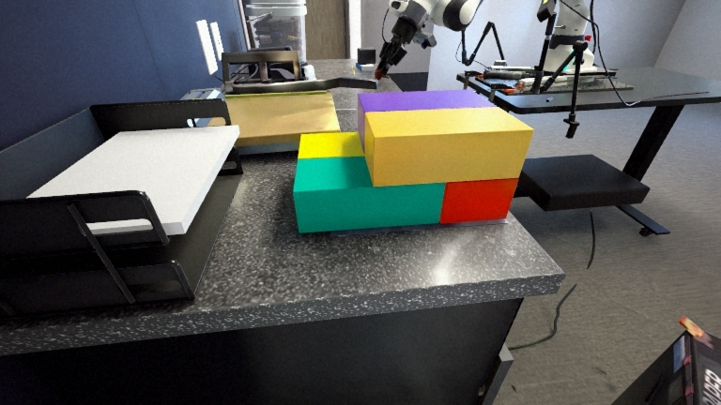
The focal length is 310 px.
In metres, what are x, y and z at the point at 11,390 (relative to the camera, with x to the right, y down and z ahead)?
(-0.371, 0.200, 0.329)

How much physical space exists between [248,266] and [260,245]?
0.125 feet

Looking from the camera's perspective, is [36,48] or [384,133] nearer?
[384,133]

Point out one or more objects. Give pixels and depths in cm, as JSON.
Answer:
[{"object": "yellow big block", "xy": [462, 155], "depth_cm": 36.9}, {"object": "red block", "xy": [455, 207], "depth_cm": 41.3}, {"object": "purple block", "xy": [380, 104], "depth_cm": 44.7}, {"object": "green big block", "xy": [344, 179], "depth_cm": 39.9}]

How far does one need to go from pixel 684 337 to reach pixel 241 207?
0.93m

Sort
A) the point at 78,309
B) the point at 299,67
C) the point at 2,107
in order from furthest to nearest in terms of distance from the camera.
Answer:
the point at 299,67
the point at 2,107
the point at 78,309

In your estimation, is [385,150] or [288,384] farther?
[288,384]

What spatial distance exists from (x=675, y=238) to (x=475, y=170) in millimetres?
2079

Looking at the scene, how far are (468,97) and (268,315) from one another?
1.344 ft

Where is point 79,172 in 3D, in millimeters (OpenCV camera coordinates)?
(-335, -36, 368)

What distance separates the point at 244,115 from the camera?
0.66 meters

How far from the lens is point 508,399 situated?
1034 mm

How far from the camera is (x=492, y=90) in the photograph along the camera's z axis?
4.153 feet

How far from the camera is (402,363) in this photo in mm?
439

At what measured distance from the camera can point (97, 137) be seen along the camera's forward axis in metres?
0.47

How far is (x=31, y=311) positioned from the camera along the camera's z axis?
0.31 metres

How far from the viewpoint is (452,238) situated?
0.41 metres

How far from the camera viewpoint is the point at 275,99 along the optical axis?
2.499 feet
